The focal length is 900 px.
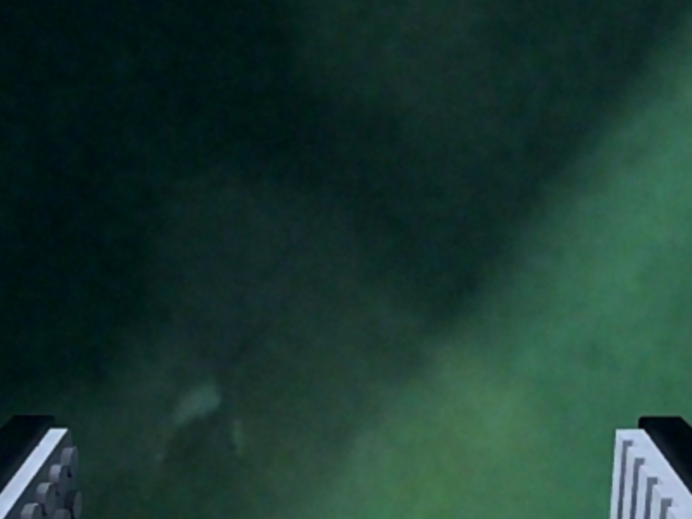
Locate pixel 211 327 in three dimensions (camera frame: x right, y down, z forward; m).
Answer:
(-0.148, 0.075, 0.994)

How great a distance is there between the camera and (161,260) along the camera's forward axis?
1004mm

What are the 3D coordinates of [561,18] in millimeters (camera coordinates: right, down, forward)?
(227, -254, 940)

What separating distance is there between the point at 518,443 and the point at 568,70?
1.297 ft

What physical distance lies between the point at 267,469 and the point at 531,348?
12.36 inches

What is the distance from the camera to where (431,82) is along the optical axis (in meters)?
0.960

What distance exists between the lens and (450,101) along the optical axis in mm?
957

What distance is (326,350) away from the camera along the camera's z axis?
974 mm

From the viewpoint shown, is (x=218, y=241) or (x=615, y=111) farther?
(x=218, y=241)

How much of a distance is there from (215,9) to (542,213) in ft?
1.394

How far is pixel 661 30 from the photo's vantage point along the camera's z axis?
0.924 m

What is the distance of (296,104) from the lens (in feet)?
3.223

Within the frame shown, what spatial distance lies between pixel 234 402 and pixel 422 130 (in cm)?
36.0

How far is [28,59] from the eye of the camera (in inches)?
40.61

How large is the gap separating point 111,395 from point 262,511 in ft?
0.695

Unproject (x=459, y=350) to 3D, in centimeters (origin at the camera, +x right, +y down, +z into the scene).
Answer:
(12.0, 9.6, 95.2)

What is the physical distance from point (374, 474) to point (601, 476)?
0.235 metres

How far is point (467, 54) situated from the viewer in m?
0.955

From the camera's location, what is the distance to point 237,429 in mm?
988
